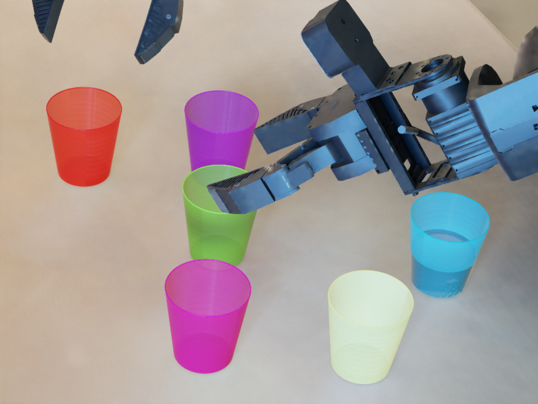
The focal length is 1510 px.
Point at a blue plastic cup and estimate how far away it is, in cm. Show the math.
Location: (447, 260)
Edge pixels: (450, 192), (450, 297)
Apparent span = 297 - 192 = 105 px
Physical span ≈ 10.2 cm
Depth = focal length · physical span / apparent span = 1510 · 10.2 / 105 = 146.7 cm
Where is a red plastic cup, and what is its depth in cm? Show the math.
Location: (90, 154)
Edge pixels: (84, 86), (84, 186)
Apparent span = 186 - 86 = 100 px
Physical span ≈ 10.4 cm
Depth = focal length · physical span / apparent span = 1510 · 10.4 / 100 = 157.0 cm
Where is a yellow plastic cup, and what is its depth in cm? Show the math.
Location: (353, 305)
Edge pixels: (369, 270), (374, 382)
Apparent span = √((374 - 369)² + (382 - 270)²) = 112 px
Physical span ≈ 10.2 cm
Depth = focal length · physical span / apparent span = 1510 · 10.2 / 112 = 137.5 cm
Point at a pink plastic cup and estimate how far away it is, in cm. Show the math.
Location: (220, 292)
Edge pixels: (203, 258), (219, 370)
Apparent span = √((219 - 203)² + (370 - 258)²) = 113 px
Physical span ≈ 10.2 cm
Depth = focal length · physical span / apparent span = 1510 · 10.2 / 113 = 136.3 cm
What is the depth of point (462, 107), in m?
1.212
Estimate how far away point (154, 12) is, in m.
1.506
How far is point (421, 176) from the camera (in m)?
1.292
